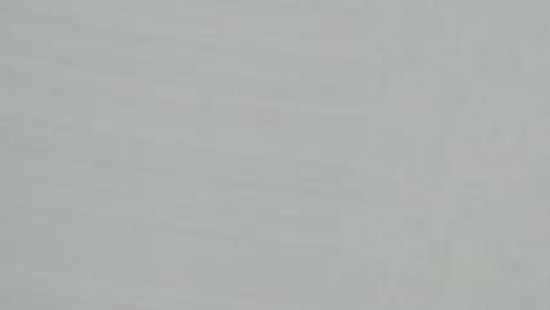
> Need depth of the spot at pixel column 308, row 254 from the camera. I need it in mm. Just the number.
355
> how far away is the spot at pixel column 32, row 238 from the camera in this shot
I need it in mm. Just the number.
358
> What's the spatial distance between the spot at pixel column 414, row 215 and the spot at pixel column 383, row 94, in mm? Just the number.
22
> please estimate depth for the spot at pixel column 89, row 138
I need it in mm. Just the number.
363
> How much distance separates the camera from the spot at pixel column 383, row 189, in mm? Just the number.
354
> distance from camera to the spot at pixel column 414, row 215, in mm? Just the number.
352
